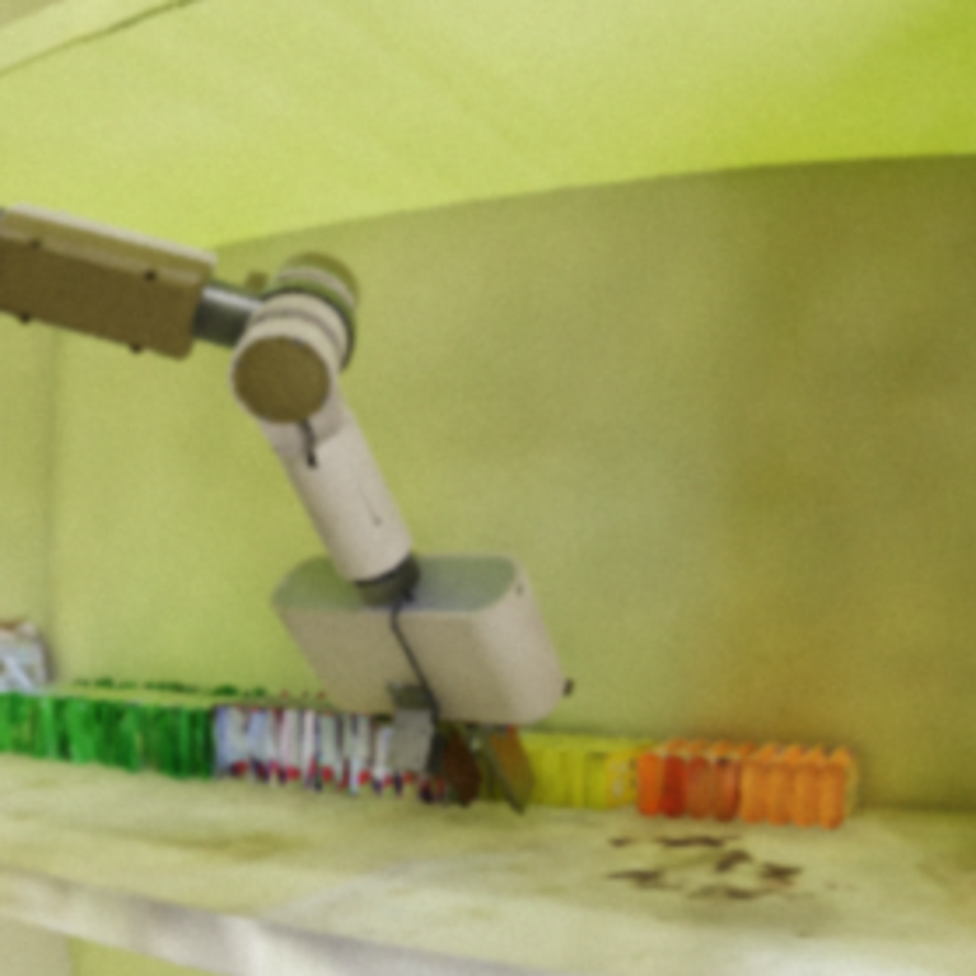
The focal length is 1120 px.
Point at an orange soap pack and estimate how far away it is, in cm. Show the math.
Pixel: (827, 781)
Endpoints: (742, 783), (856, 788)
Span in the image = √((856 − 742)² + (788 − 783)²) = 114 px
True span ≈ 7.0 cm
Distance = focal length × true span ÷ span in the image = 1120 × 7.0 ÷ 114 = 68.8 cm
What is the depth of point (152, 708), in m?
0.796
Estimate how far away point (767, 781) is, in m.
0.655
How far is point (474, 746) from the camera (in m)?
0.725
